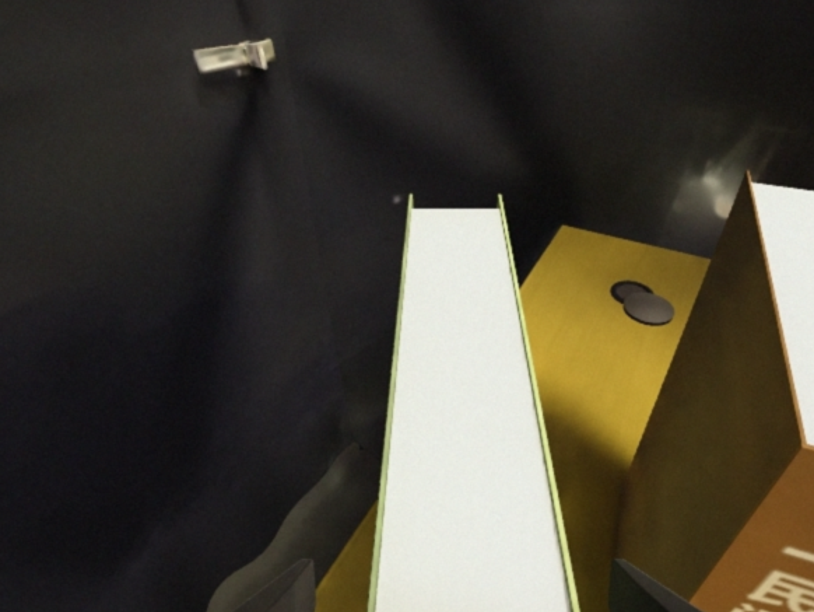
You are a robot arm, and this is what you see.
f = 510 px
<question>Is the spot at <456, 334> less than 100 mm away from the gripper tips or not? Format: JSON</question>
<answer>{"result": true}</answer>
<question>Tell me which way, left or right, the TCP should go for the spot at <744, 542>. Format: JSON</question>
<answer>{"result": "right"}</answer>
<question>The gripper tips — how far from the spot at <809, 552>? Measure in millimeters. Format: JSON</question>
<answer>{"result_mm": 100}</answer>
<question>What's the approach-axis offset to the spot at <744, 542> from the fingertips? Measure in millimeters. Format: JSON</question>
<answer>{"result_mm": 20}</answer>
